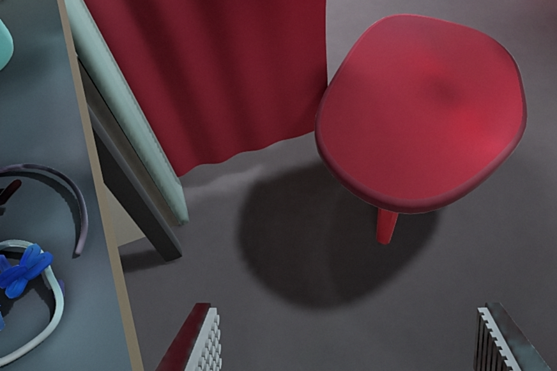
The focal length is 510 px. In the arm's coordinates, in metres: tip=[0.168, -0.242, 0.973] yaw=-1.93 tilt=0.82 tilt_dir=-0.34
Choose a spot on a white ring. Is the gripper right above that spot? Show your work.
White ring: at (57, 297)
Where the gripper would land: below the image
Gap right in the image ≈ -0.195 m
Gap up in the image ≈ 0.056 m
Image right, in the arm's axes = (cos(yaw), sin(yaw)) = (cos(-1.93), sin(-1.93)) = (-0.352, -0.936)
Image up, in the arm's axes = (-sin(yaw), cos(yaw)) = (0.936, -0.352)
Move = gap right · image right + gap up · image up = -0.195 · (-0.352, -0.936) + 0.056 · (0.936, -0.352) = (0.121, 0.163) m
Goal = tip + move = (0.168, -0.242) + (0.121, 0.163) = (0.289, -0.079) m
Length of the move = √(0.121² + 0.163²) = 0.203 m
Lined up (within 0.02 m)? 0.203 ≥ 0.02, so no
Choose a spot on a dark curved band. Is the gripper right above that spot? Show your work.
Dark curved band: at (20, 166)
Where the gripper would land: below the image
Gap right in the image ≈ -0.259 m
Gap up in the image ≈ 0.161 m
Image right, in the arm's axes = (cos(yaw), sin(yaw)) = (cos(-1.93), sin(-1.93)) = (-0.352, -0.936)
Image up, in the arm's axes = (-sin(yaw), cos(yaw)) = (0.936, -0.352)
Move = gap right · image right + gap up · image up = -0.259 · (-0.352, -0.936) + 0.161 · (0.936, -0.352) = (0.242, 0.186) m
Goal = tip + move = (0.168, -0.242) + (0.242, 0.186) = (0.410, -0.056) m
Length of the move = √(0.242² + 0.186²) = 0.305 m
Lined up (within 0.02 m)? 0.305 ≥ 0.02, so no
